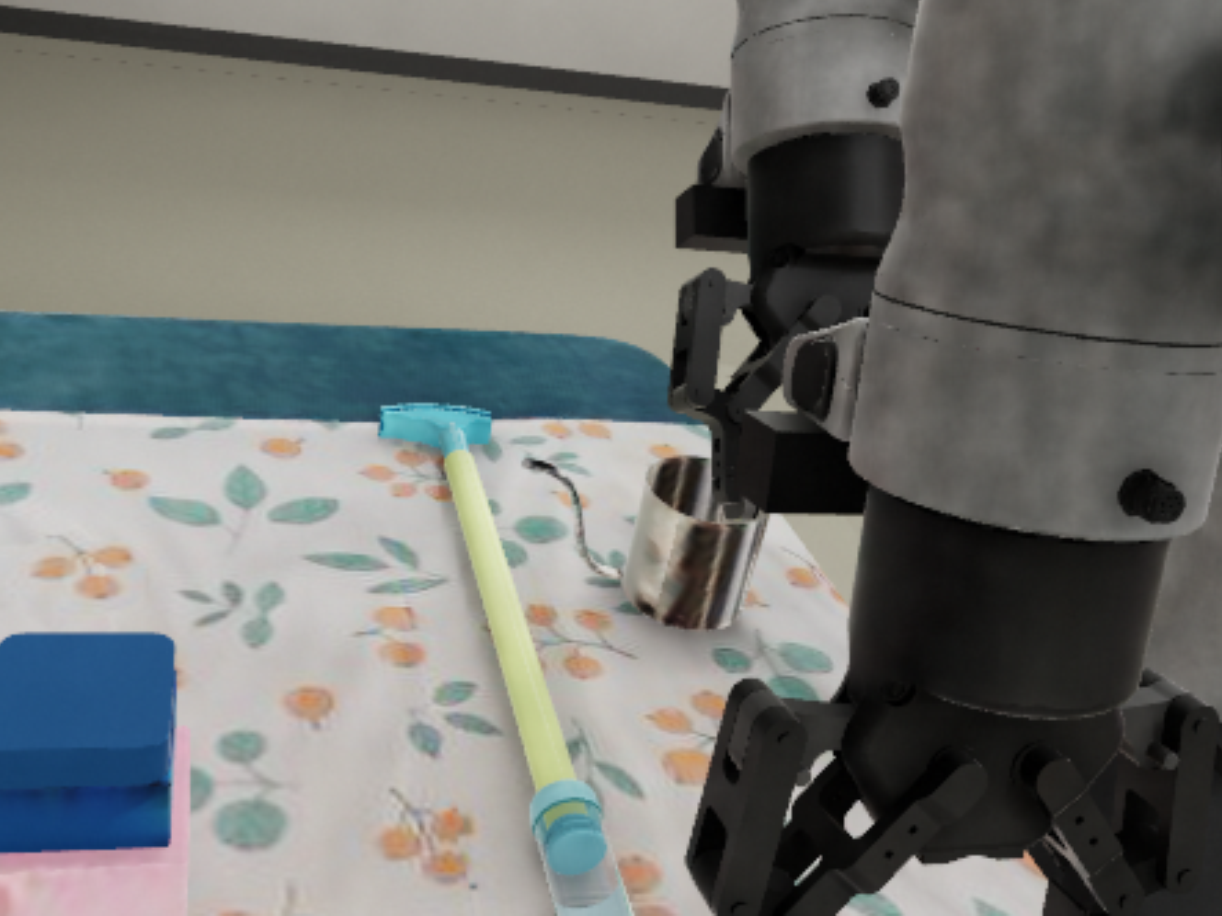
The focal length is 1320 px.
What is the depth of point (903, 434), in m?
0.317
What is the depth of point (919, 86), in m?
0.312
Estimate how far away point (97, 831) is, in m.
0.459
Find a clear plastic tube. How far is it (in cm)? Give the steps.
Pixel: (586, 878)
Endpoints: (543, 863), (609, 843)
Size in the image = √((609 - 543)² + (863 - 843)²) = 69 px
True size ≈ 2.9 cm
Distance = focal length · true size / size in the image = 1320 · 2.9 / 69 = 55.5 cm
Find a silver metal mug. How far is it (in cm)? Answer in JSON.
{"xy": [713, 578], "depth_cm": 73.2}
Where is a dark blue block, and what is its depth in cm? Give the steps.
Pixel: (53, 787)
Endpoints: (74, 632), (74, 849)
Size in the image = 849 - 632 = 217 px
True size ≈ 7.7 cm
Distance = focal length · true size / size in the image = 1320 · 7.7 / 217 = 46.8 cm
